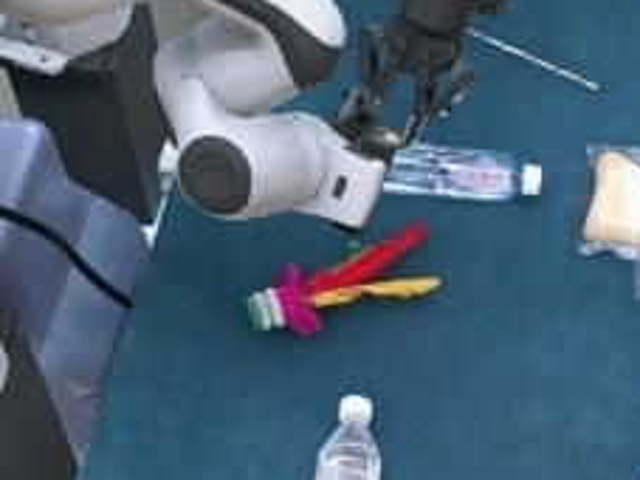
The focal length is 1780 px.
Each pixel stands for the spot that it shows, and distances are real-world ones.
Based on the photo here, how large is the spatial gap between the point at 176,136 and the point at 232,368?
38.2cm

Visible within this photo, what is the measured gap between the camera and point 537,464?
1.775 meters

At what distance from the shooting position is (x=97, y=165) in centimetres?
226.6

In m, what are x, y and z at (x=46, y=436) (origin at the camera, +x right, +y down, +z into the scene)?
(-0.313, 0.224, 2.025)

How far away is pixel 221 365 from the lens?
1.859 m

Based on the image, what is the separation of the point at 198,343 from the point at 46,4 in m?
0.577

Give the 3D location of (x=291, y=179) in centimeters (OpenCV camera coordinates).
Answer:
(-2.5, -5.3, 155.6)

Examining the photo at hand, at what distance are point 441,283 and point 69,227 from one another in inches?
19.43

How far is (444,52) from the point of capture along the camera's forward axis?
1.798 m

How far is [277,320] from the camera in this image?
1.859 metres

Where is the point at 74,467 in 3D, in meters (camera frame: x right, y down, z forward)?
(-0.299, 0.276, 2.153)

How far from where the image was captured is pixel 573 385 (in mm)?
1820

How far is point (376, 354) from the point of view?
6.085 feet

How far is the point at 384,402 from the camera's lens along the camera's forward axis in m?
1.823

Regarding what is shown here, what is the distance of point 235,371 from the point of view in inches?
73.01

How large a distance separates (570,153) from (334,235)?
0.919 ft

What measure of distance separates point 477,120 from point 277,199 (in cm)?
52.0
